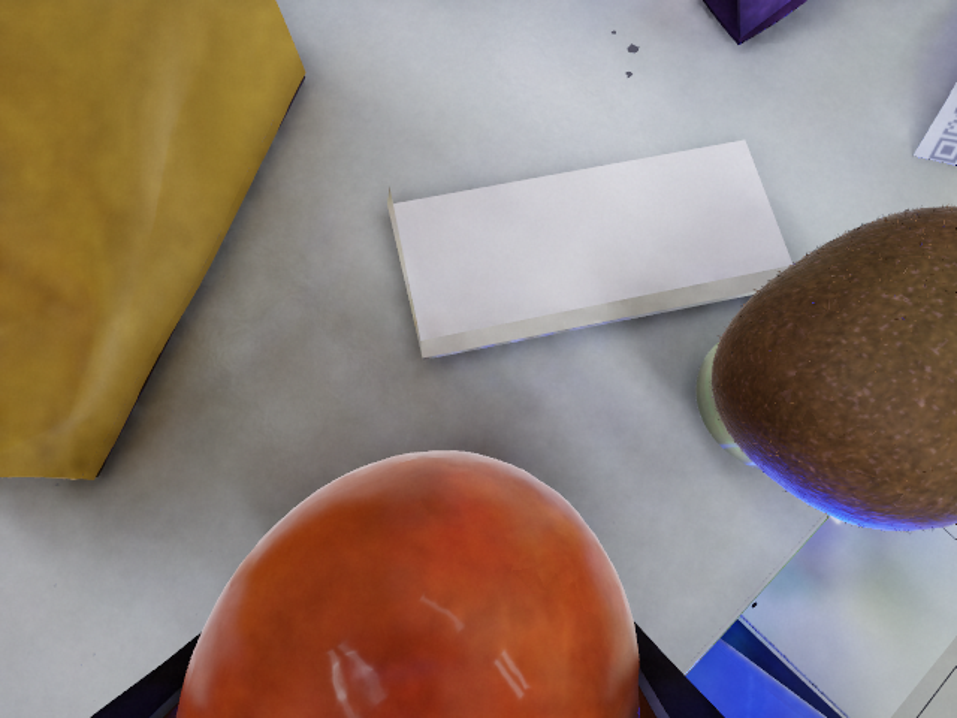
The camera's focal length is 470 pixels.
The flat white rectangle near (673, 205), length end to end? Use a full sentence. End to end, the flat white rectangle near (673, 205) spans about 0.122m.
